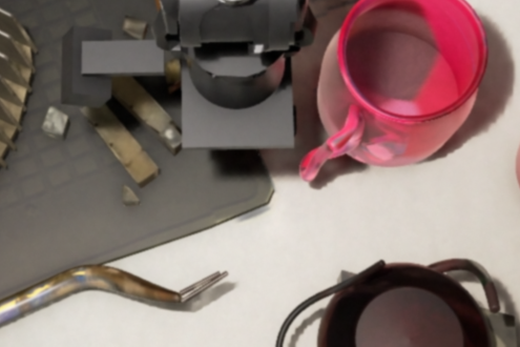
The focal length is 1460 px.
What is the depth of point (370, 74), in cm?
100.6
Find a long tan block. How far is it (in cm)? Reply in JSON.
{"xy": [123, 149], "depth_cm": 97.1}
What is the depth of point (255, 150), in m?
0.987
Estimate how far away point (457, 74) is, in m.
0.997
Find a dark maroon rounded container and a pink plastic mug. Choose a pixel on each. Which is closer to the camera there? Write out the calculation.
Dark maroon rounded container: pixel (418, 308), depth ≈ 88.0 cm
Pink plastic mug: pixel (416, 97), depth ≈ 100.0 cm
Depths: 88.0 < 100.0
Closer: dark maroon rounded container
